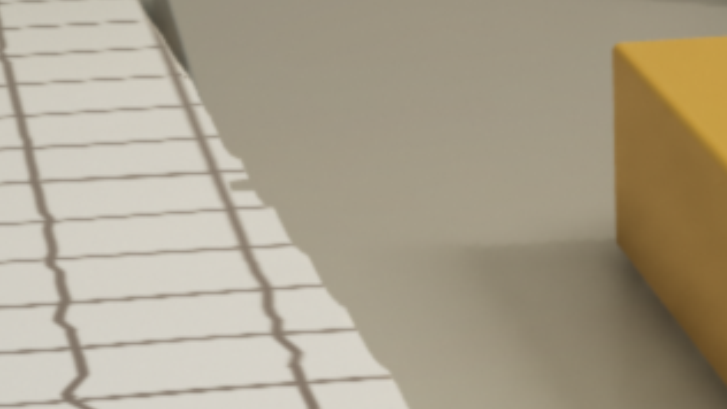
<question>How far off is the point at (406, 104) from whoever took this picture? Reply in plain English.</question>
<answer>That's 1229 millimetres.</answer>
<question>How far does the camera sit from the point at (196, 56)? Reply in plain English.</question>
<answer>That's 1297 millimetres.</answer>
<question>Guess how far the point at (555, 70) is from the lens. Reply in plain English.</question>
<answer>1265 millimetres.</answer>
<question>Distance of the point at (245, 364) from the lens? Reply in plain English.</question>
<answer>The depth is 987 millimetres.</answer>
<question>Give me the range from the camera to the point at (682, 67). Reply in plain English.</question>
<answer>Looks like 1029 millimetres.</answer>
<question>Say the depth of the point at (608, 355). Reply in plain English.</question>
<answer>It's 985 millimetres away.</answer>
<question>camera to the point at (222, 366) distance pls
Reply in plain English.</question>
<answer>It's about 986 millimetres away.</answer>
